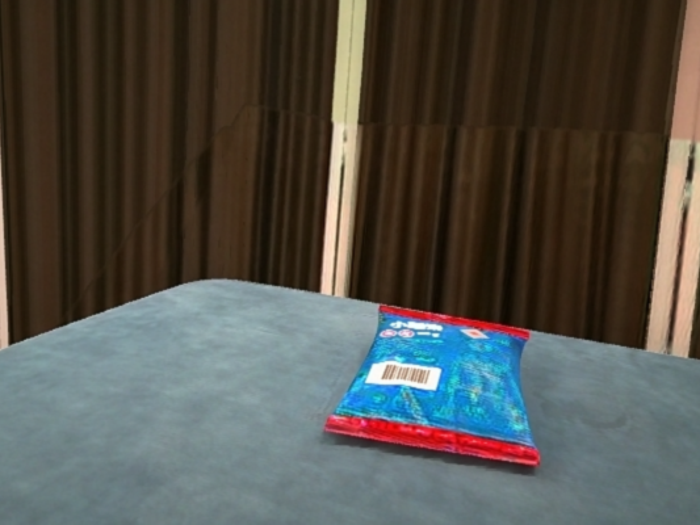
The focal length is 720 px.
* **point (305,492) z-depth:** 0.367 meters
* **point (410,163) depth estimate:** 1.139 meters
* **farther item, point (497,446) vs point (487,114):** Point (487,114)
